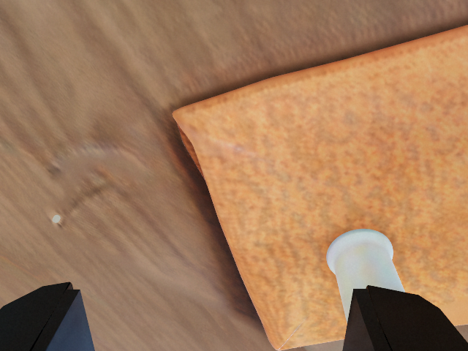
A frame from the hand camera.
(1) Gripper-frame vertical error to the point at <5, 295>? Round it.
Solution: The up/down offset of the point at <5, 295> from the tool axis, in the gripper's own frame, is 10cm down.
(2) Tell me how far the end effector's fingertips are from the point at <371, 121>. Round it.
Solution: Measured at the fingertips, my distance to the point at <371, 121> is 11cm.
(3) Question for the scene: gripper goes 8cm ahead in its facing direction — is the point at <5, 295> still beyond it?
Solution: yes
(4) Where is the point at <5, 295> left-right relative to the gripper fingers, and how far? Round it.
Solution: Centering the tool tip on the point at <5, 295> calls for a sideways translation of 11cm left.
